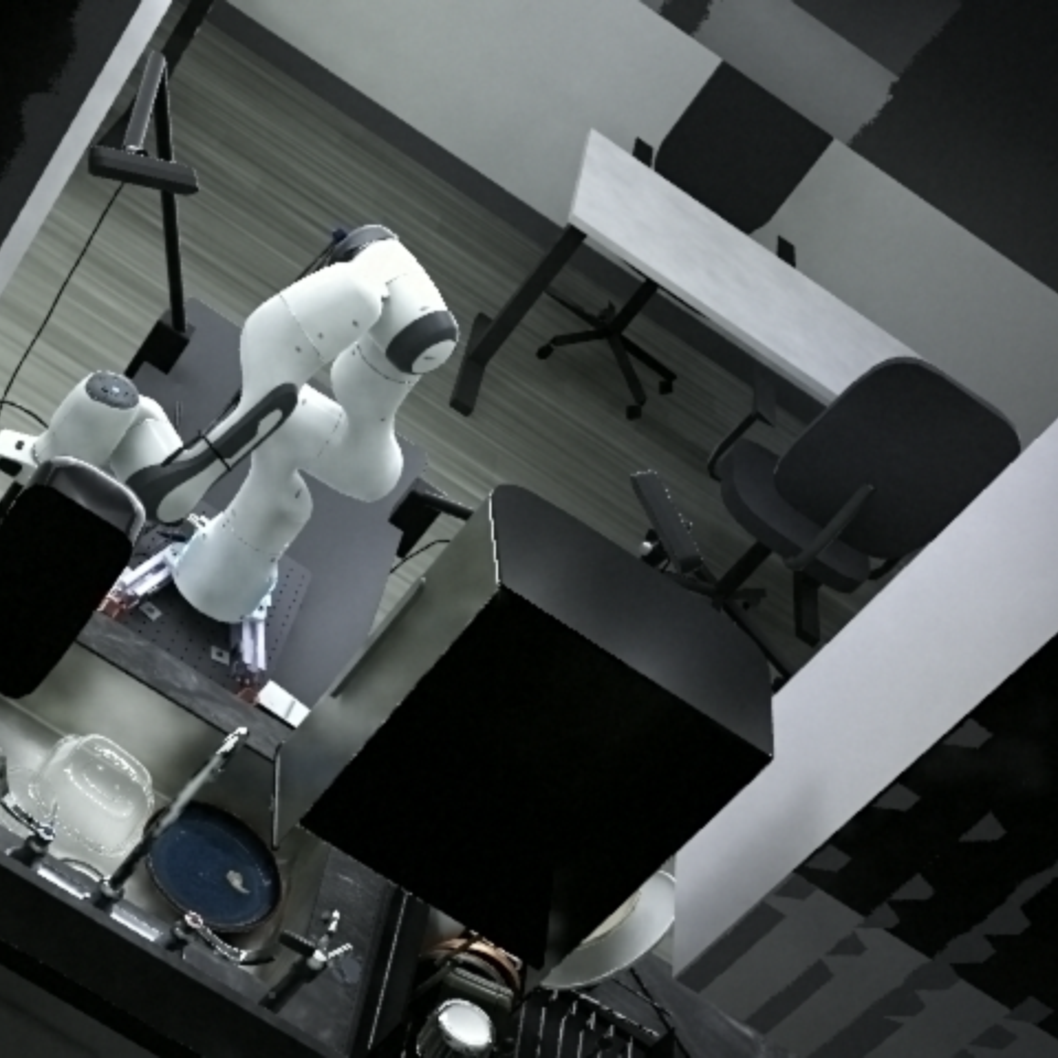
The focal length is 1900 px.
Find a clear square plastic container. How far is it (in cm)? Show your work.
Location: (104, 816)
Endpoints: (64, 834), (125, 751)
Span in the image = sqrt((125 - 64)**2 + (834 - 751)**2) = 103 px
Real span ~ 14.7 cm
Depth = focal length * real span / span in the image = 1900 * 14.7 / 103 = 271.2 cm
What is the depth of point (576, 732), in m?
2.129
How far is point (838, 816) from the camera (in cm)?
189.7
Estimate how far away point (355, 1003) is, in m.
2.390
